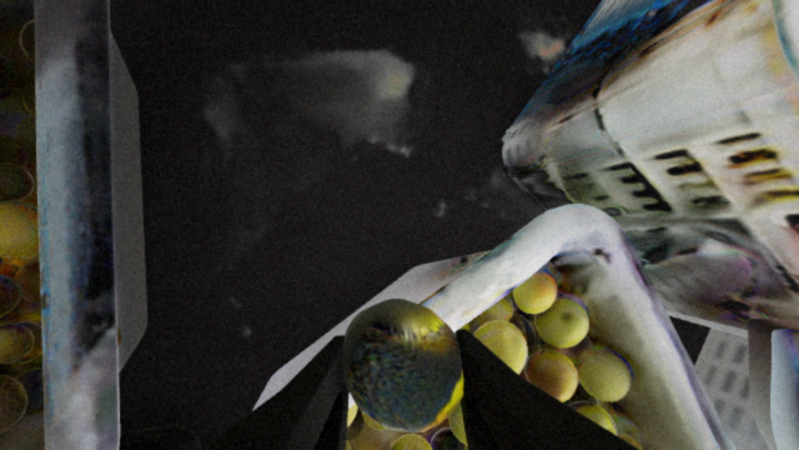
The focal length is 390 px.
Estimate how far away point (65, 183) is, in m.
0.154
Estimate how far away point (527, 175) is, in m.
0.435
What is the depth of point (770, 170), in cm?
23.1
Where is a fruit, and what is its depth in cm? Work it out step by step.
Pixel: (397, 343)
Opposite edges: (402, 299), (402, 431)
Apparent size = 431 − 299 = 132 px
Real size ≈ 3.2 cm
Distance = focal length × real size / apparent size = 390 × 3.2 / 132 = 9.5 cm
